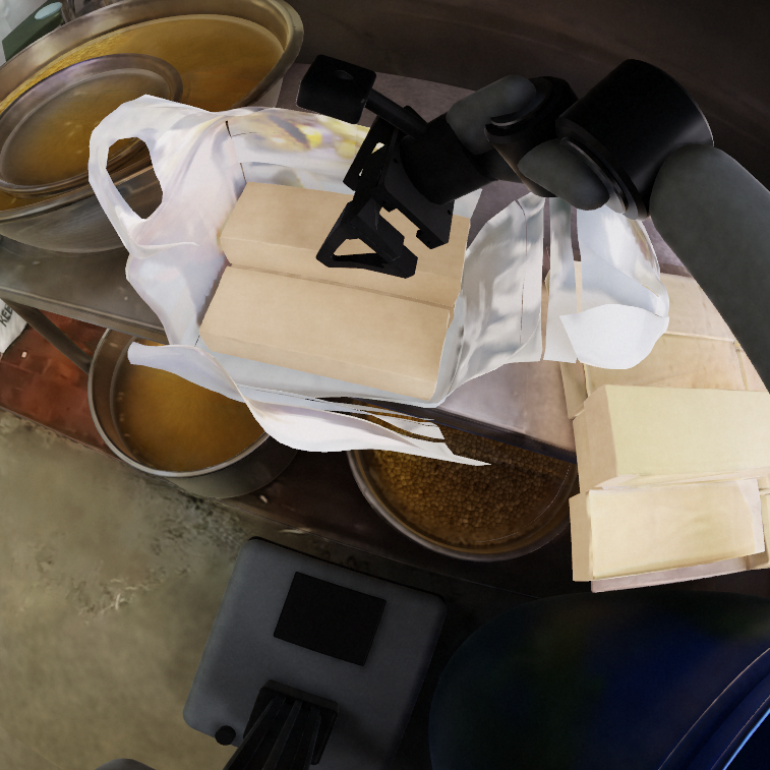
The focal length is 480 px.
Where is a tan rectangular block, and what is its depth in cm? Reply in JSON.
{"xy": [401, 332], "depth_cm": 41.2}
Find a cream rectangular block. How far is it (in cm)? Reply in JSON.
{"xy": [603, 535], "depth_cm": 33.8}
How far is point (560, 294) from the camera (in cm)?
28.7
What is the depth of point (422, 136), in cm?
27.0
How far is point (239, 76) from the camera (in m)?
0.457
